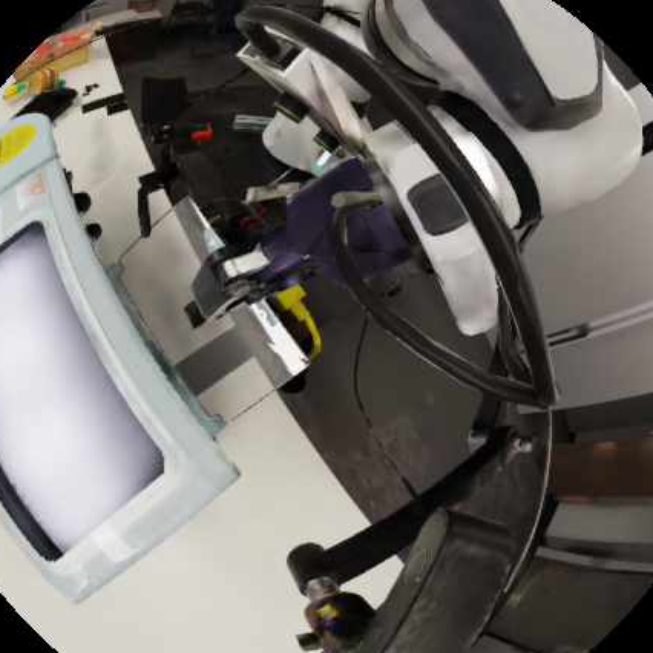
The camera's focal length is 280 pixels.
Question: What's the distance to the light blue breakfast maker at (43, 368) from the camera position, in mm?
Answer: Roughly 122 mm.

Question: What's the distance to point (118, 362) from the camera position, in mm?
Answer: Roughly 138 mm.

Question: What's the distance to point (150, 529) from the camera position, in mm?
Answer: Roughly 115 mm.

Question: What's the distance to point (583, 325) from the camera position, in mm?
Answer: Roughly 1245 mm.

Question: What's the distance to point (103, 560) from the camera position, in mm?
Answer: Roughly 91 mm.

